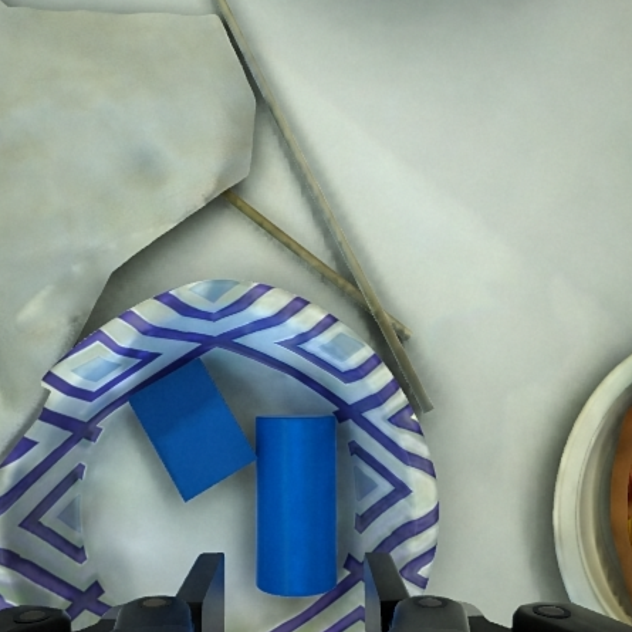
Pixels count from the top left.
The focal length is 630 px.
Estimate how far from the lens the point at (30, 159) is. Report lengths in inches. 9 in
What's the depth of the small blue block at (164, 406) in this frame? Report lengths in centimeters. 22 cm
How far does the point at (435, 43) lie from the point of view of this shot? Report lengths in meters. 0.27 m
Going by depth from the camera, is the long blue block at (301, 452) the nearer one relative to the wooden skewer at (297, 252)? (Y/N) Y
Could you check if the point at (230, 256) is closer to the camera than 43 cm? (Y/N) Y
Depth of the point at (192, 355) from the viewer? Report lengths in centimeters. 23 cm
